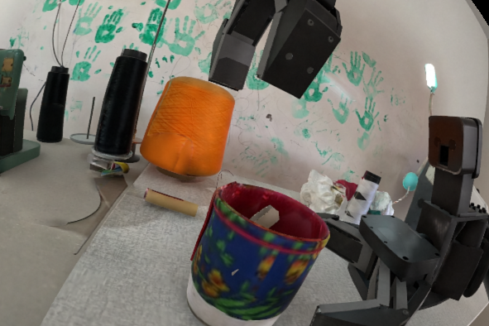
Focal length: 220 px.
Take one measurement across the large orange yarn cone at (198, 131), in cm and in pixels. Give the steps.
Actual size ≈ 14.4 cm
Opposite edges: (149, 119), (226, 138)
Size in the image = √((226 − 149)² + (138 − 119)²) = 79 px
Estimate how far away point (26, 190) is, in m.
0.231
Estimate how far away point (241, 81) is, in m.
0.151
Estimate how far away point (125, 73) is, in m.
0.304
